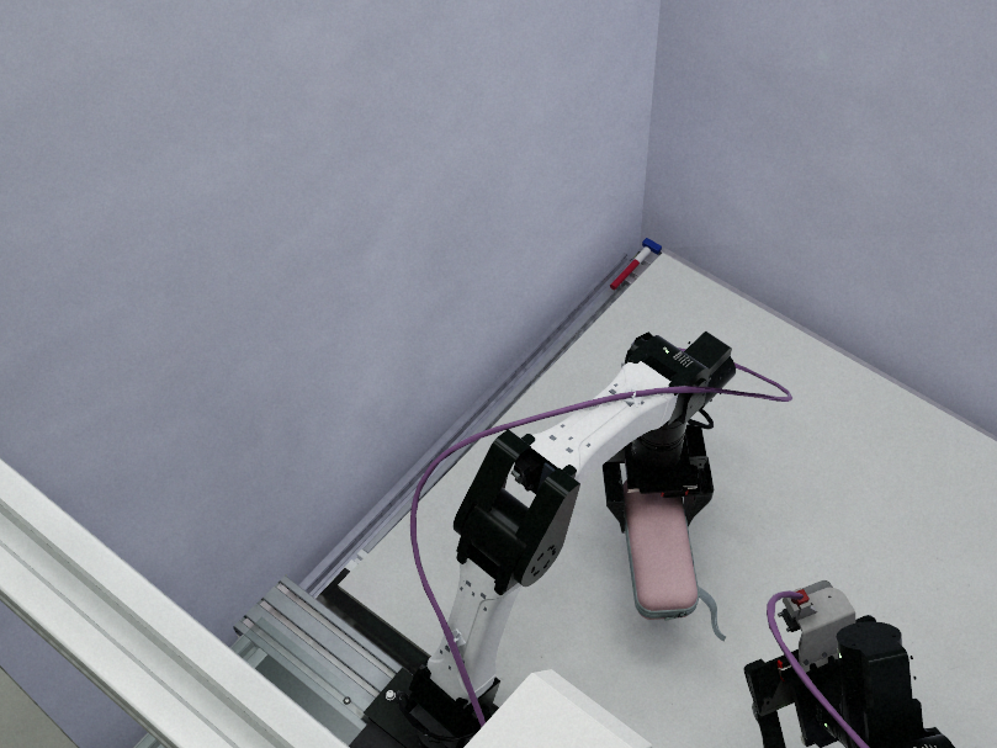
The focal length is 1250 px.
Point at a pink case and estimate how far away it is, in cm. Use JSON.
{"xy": [655, 553], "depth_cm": 143.2}
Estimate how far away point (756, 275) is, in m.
1.828
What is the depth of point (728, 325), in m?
1.807
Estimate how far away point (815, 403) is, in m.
1.730
